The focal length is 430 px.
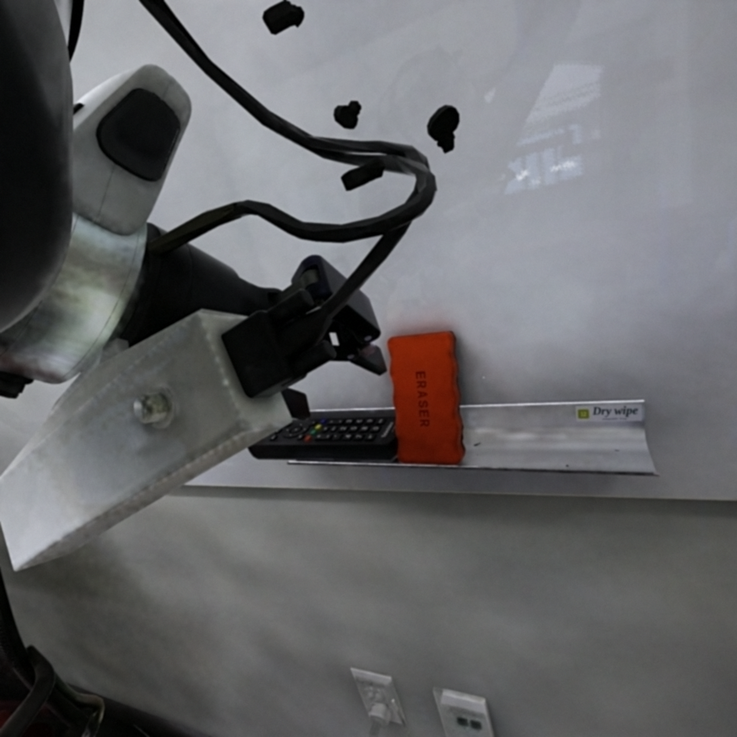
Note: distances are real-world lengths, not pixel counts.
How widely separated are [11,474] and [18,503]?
0.038ft

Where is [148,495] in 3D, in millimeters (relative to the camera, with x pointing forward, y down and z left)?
(140, 42, 72)

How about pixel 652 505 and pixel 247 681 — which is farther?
pixel 247 681

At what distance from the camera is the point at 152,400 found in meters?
0.119

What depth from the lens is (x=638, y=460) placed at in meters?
0.317

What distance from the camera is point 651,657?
0.458 meters

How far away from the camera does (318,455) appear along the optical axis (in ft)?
1.324

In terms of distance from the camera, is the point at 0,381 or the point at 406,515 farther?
the point at 406,515

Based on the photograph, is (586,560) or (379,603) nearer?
(586,560)

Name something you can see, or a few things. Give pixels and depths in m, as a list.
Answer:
- orange eraser (424,433): 0.358 m

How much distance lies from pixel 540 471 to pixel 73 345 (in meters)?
0.300

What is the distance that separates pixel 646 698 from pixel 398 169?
2.072 feet

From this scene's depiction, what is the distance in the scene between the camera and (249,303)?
0.688 feet

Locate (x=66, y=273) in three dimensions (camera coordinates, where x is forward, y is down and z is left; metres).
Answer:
(0.141, -0.031, 0.100)

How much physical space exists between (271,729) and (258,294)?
103.5cm

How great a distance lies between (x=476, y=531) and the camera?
1.559ft

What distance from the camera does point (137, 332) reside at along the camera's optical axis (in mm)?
170

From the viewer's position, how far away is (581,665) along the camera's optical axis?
50.0 cm
